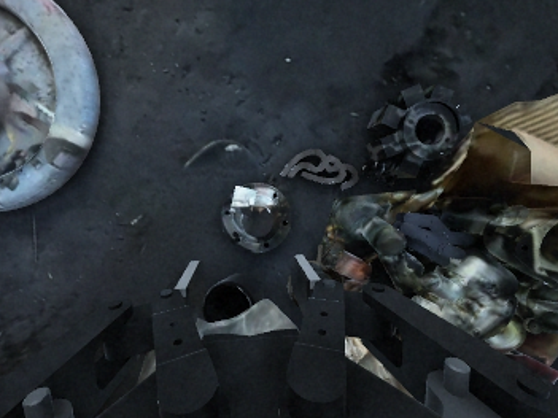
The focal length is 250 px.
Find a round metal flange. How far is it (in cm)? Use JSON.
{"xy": [245, 207], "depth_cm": 20.8}
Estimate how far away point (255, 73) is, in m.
0.241
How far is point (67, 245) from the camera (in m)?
0.250
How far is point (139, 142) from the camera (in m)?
0.244
